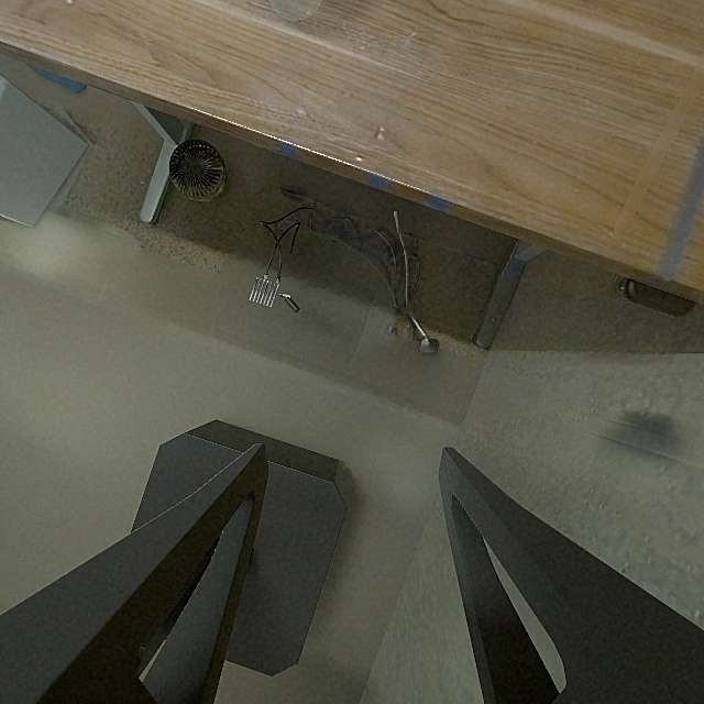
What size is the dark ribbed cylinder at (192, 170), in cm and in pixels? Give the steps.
True size ≈ 22.1 cm
Opposite edges: (169, 170), (226, 170)
Size in the image = 226 - 169 = 57 px
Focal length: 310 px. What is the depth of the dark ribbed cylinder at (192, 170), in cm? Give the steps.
Depth = focal length * true size / size in the image = 310 * 22.1 / 57 = 120.2 cm
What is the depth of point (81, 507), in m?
1.181
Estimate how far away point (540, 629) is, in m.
0.544
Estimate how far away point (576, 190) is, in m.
0.308
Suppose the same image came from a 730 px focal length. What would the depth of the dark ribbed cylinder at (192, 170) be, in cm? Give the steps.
Depth = focal length * true size / size in the image = 730 * 22.1 / 57 = 283.0 cm
